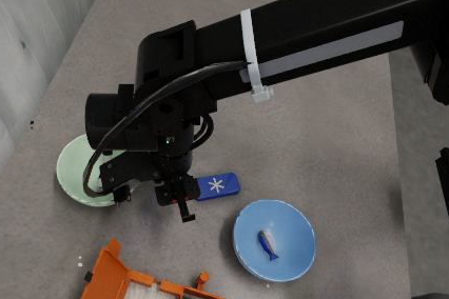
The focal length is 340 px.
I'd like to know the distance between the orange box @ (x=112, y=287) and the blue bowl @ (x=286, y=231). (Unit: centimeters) Around 29.6cm, point to point.
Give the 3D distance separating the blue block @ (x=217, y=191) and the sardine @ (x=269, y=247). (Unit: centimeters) Best guess: 12.6cm.
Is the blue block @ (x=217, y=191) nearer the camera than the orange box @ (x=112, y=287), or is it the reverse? That would be the orange box.
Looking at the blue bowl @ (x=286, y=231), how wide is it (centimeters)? Something like 13.1cm.
